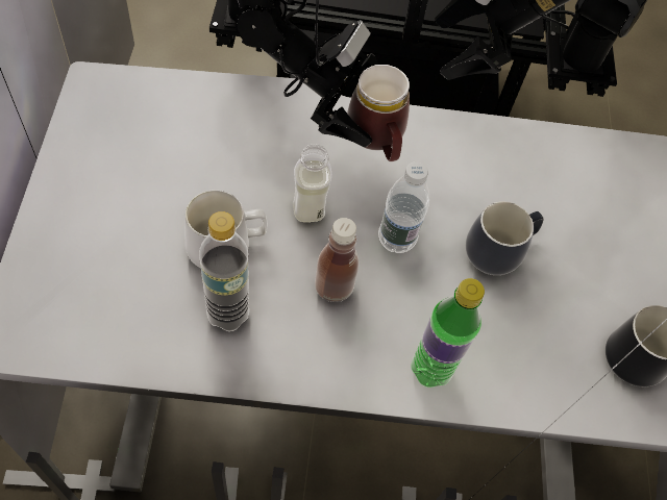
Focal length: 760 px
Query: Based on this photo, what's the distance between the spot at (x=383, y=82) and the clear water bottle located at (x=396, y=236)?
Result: 9.0 in
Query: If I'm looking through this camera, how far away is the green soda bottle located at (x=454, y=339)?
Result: 35.7 in
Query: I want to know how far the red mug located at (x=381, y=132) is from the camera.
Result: 43.4 in
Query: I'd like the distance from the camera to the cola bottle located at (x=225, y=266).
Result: 36.0 in
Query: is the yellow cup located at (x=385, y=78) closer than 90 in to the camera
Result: yes
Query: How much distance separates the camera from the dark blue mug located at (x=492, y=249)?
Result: 43.1 in
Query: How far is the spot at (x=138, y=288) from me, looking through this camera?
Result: 43.1 in
